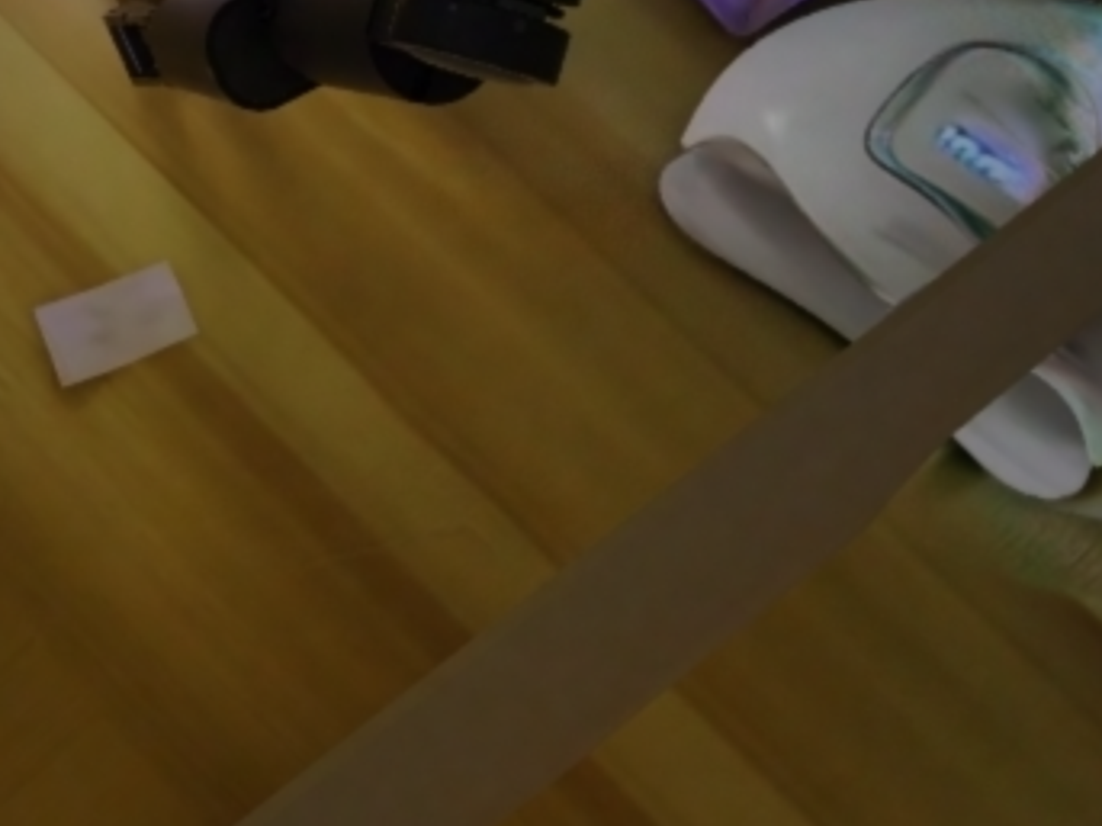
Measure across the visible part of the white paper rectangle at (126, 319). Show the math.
Physical span ≈ 6.0 cm
Edges: (48, 348), (182, 299)
Apparent span = √((182 - 48)² + (348 - 299)²) = 143 px
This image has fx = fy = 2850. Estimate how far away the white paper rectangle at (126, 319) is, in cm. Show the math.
Distance from the camera = focal length · physical span / apparent span = 2850 · 6.0 / 143 = 119.6 cm
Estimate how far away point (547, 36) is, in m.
0.884
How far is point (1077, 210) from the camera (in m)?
0.790
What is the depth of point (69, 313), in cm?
118.4
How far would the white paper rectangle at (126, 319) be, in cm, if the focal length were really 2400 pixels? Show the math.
Distance from the camera = focal length · physical span / apparent span = 2400 · 6.0 / 143 = 100.7 cm
